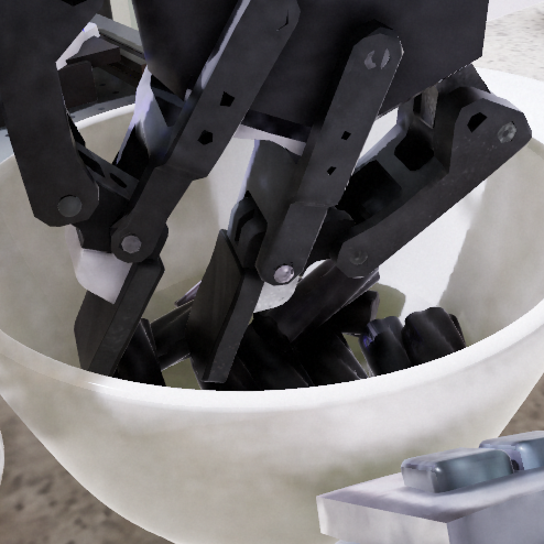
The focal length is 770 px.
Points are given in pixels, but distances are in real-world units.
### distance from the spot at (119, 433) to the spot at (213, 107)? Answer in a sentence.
A straight line from the spot at (119, 433) to the spot at (213, 107) would be 6.6 cm long.

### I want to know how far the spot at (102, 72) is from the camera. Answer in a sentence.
Seen from the camera, the spot at (102, 72) lies at a depth of 69.0 cm.

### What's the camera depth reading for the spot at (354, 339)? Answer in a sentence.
The spot at (354, 339) lies at roughly 25.3 cm from the camera.

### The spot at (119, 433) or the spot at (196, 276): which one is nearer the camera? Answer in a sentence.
In the depth comparison of the spot at (119, 433) and the spot at (196, 276), the closer one is the spot at (119, 433).

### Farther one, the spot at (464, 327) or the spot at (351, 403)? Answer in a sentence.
When the spot at (464, 327) and the spot at (351, 403) are compared by camera distance, the farther is the spot at (464, 327).

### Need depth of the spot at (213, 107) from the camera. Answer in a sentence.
The picture puts the spot at (213, 107) at a depth of 15.4 cm.

